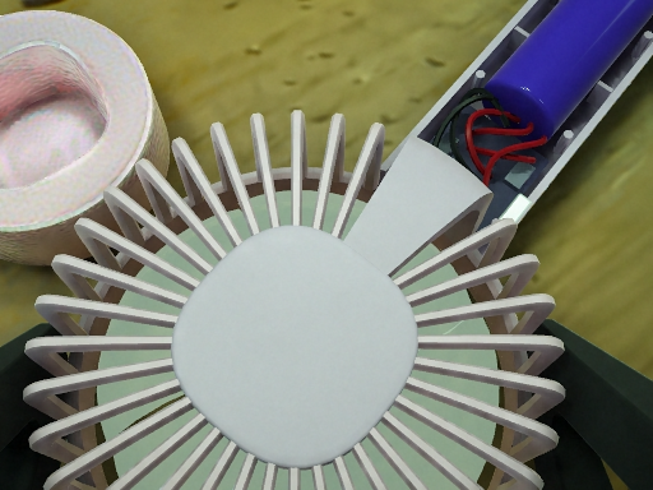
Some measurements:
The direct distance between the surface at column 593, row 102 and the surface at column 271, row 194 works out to 7 centimeters.
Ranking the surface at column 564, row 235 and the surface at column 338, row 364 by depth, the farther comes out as the surface at column 564, row 235.
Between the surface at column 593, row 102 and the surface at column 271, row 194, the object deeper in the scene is the surface at column 593, row 102.
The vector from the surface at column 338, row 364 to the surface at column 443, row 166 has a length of 3 centimeters.
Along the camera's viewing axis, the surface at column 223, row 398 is 9 centimeters out.
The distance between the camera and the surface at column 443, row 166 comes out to 10 centimeters.
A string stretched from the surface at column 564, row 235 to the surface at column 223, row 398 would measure 8 centimeters.
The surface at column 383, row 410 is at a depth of 9 centimeters.
